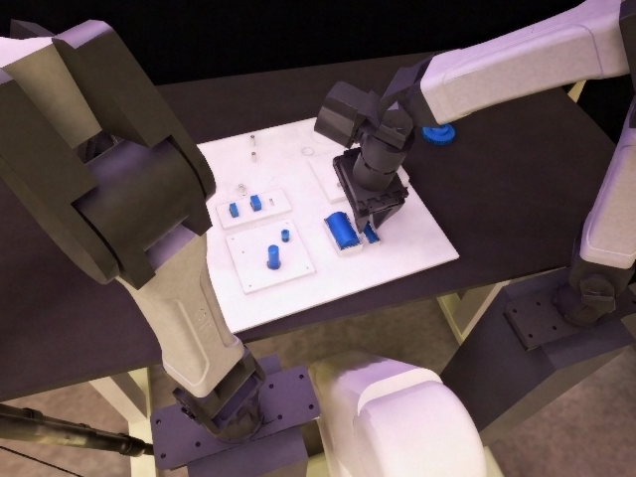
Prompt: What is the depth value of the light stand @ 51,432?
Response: 68 centimetres

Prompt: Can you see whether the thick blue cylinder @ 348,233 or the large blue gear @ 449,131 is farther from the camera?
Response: the large blue gear

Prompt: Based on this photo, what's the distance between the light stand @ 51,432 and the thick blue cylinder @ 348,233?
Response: 52 centimetres

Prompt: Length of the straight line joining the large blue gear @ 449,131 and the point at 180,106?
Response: 53 centimetres

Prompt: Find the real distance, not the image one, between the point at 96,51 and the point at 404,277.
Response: 56 centimetres

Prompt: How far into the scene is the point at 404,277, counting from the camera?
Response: 73 centimetres

